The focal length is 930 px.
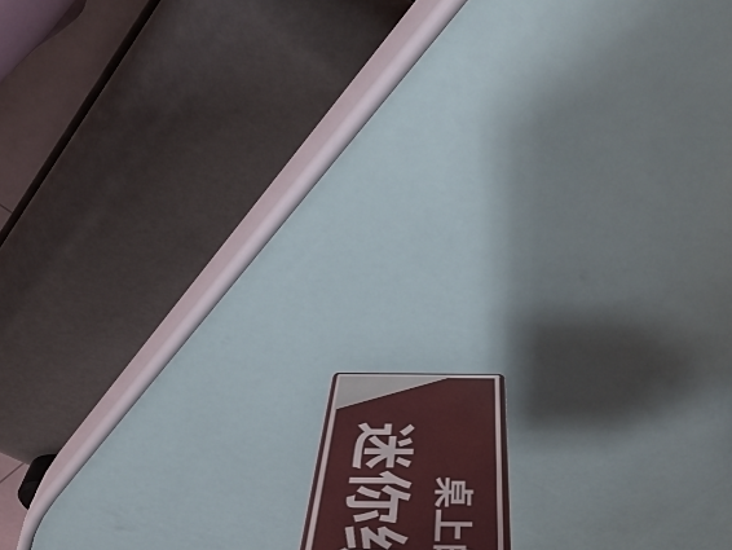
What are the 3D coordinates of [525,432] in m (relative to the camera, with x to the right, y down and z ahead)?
(0.026, 0.026, 0.152)

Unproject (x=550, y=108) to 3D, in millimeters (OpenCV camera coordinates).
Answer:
(23, -21, 114)

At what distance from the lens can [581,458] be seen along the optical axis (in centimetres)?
15.5

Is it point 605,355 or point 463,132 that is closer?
point 463,132

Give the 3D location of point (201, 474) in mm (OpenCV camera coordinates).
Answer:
(-28, 34, 165)

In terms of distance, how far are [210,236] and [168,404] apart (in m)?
0.424

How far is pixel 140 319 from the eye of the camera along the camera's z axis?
621 millimetres

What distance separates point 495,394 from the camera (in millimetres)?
98

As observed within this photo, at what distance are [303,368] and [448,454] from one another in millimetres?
58

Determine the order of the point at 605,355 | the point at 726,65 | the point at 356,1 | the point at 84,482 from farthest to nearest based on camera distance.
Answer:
the point at 356,1 → the point at 84,482 → the point at 605,355 → the point at 726,65

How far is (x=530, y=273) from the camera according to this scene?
13.1cm

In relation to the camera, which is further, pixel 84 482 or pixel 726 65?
pixel 84 482

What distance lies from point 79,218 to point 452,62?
0.498 m

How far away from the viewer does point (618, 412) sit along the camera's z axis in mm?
147

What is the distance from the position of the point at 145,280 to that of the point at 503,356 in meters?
0.484

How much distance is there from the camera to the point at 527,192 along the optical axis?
122 mm

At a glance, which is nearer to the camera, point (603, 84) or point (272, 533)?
point (603, 84)

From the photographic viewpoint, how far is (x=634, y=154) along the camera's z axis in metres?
0.117

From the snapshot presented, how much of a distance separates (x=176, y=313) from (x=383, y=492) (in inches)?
2.66

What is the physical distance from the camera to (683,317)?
13.3cm

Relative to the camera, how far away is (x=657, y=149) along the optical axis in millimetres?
116

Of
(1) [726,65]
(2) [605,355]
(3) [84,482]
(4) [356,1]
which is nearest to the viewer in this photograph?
(1) [726,65]

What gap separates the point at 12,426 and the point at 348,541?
0.668 meters
